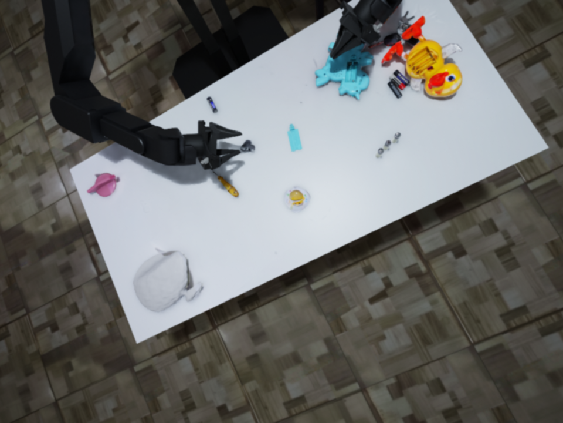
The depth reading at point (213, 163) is 0.703 m.
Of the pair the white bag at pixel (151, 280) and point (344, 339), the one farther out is point (344, 339).
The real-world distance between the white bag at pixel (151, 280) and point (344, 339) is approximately 1.190 m.
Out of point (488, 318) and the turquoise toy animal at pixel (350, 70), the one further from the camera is point (488, 318).
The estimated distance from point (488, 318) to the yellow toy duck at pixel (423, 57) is 1.380 m.
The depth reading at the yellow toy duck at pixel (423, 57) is 0.848 m.
